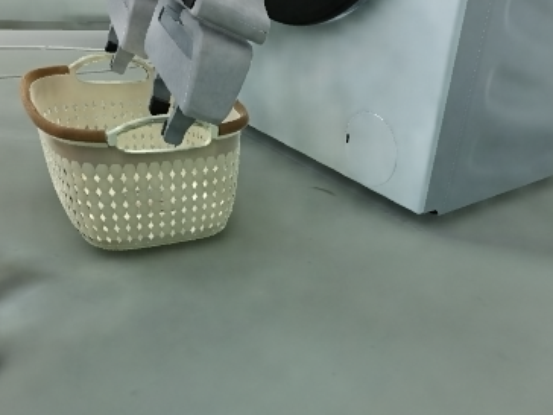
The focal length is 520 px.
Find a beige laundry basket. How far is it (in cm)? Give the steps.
Pixel: (176, 177)
Opposite edges: (47, 162), (241, 130)
Size in the image = sqrt((241 - 47)**2 + (162 - 130)**2) = 197 px
Actual size ~ 21.6 cm
Depth = focal length * actual size / size in the image = 520 * 21.6 / 197 = 57.0 cm
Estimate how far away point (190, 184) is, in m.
0.594
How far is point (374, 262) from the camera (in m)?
0.664
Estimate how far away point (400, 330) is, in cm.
54.9
